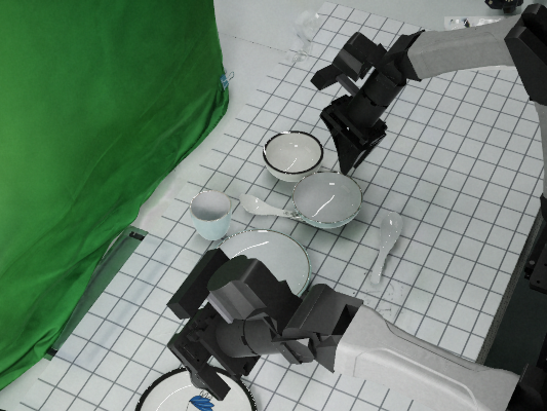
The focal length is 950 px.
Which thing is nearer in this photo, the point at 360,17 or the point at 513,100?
the point at 513,100

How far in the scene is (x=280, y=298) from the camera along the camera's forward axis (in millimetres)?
1045

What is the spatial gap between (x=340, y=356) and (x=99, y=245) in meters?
0.740

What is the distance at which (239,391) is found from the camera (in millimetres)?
1461

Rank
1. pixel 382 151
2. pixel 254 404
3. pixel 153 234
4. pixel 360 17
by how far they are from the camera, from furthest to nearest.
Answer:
1. pixel 360 17
2. pixel 382 151
3. pixel 153 234
4. pixel 254 404

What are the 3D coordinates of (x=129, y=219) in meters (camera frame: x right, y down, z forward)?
(-0.254, 0.025, 1.673)

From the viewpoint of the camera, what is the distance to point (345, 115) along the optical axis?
1629 mm

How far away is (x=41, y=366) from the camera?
152.1 centimetres

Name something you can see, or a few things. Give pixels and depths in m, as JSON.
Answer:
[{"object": "white spoon", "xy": [388, 238], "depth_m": 1.666}, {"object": "pale blue cup", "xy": [204, 210], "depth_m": 1.685}, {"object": "green curtain panel", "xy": [189, 98], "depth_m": 1.764}, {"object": "white bowl", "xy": [287, 164], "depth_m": 1.789}]

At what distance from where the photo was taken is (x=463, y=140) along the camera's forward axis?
1829mm

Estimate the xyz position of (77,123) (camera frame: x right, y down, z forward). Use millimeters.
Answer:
(-314, -131, 1511)

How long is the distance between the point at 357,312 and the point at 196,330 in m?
0.216

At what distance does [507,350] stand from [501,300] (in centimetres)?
85.0

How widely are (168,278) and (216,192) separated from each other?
0.564ft

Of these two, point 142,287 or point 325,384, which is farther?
point 142,287

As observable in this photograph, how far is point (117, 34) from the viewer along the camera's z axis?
59.90 inches

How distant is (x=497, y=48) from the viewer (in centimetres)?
138.7

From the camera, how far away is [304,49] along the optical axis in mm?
2022
